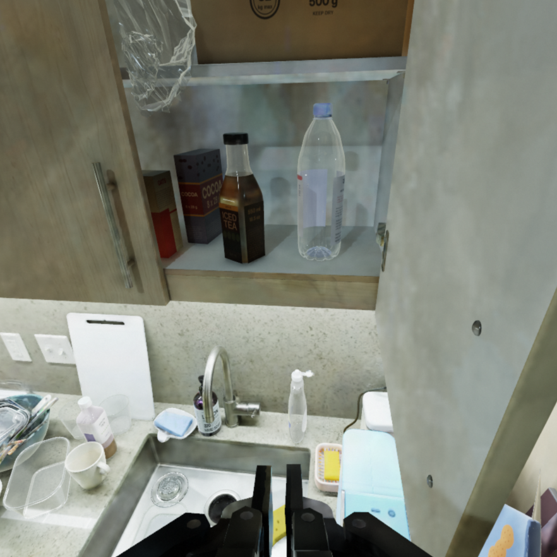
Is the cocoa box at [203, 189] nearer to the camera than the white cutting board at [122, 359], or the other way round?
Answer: cocoa box
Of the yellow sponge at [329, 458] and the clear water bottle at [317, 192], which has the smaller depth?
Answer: clear water bottle
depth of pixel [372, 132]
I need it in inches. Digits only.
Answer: 28.5
